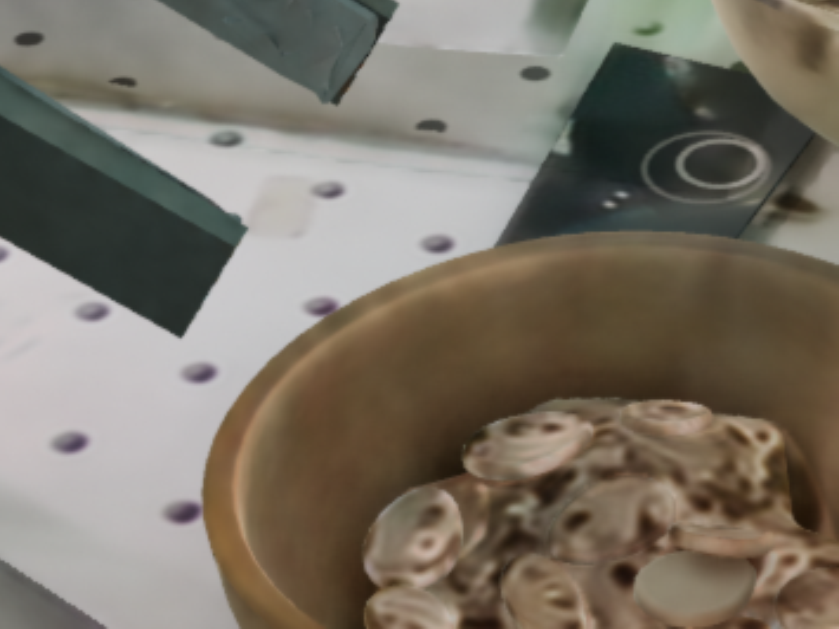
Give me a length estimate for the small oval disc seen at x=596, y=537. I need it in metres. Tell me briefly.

Around 0.018 metres long.

